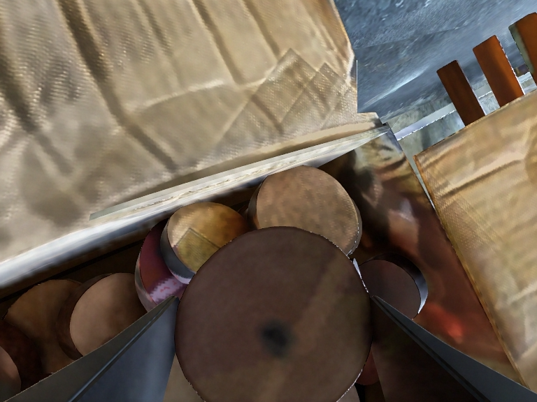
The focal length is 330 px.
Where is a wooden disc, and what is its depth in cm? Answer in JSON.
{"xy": [266, 301], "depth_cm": 11.5}
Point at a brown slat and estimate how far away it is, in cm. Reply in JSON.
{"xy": [458, 92], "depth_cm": 76.4}
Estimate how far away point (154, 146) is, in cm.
15.8
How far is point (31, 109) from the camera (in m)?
0.134
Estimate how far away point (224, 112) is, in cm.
18.2
